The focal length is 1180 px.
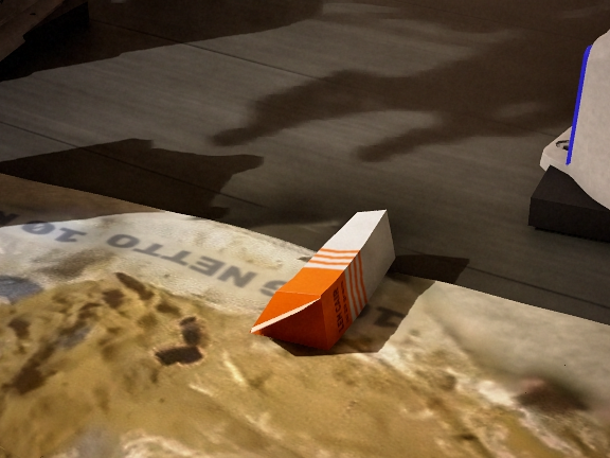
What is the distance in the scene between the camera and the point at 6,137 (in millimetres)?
816

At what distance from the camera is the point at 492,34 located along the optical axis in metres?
1.007

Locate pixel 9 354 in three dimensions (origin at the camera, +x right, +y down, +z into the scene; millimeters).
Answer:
(-141, 60, 564)

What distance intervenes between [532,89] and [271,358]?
414mm

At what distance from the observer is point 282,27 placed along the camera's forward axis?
3.332 ft

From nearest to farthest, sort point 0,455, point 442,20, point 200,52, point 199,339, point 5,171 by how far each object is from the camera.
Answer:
1. point 0,455
2. point 199,339
3. point 5,171
4. point 200,52
5. point 442,20

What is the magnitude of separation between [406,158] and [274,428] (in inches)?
12.09

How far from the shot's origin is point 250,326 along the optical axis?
600 mm

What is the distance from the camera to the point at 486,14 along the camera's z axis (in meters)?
1.052

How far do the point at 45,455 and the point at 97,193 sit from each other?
10.33 inches

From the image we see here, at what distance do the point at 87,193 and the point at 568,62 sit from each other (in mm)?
428

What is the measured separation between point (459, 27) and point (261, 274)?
0.455 metres

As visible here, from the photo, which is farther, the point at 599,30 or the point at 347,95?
the point at 599,30

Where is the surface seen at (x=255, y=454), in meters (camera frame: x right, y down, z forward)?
(-0.021, 0.098, 0.514)

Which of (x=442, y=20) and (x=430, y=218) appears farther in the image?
(x=442, y=20)

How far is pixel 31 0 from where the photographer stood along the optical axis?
99.5cm

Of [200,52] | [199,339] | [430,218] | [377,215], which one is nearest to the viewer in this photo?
[199,339]

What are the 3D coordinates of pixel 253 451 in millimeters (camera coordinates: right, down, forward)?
(-22, 97, 516)

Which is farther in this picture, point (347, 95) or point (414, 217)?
point (347, 95)

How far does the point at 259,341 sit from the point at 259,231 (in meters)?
0.131

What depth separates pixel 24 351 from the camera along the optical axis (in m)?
0.566

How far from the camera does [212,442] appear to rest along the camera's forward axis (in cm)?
52.0

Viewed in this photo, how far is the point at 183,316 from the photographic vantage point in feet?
1.992
